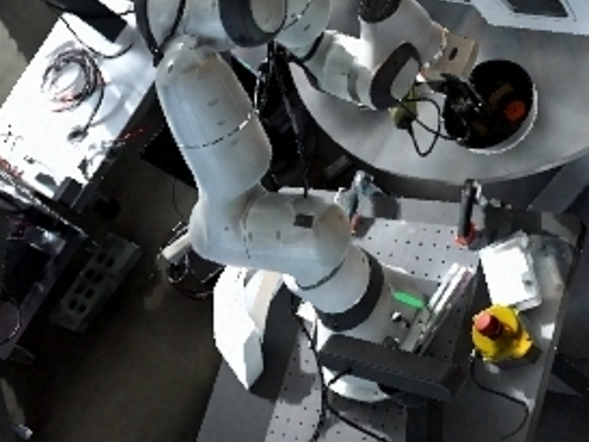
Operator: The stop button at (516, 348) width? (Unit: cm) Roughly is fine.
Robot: 10 centimeters
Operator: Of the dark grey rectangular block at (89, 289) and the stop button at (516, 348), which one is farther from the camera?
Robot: The dark grey rectangular block
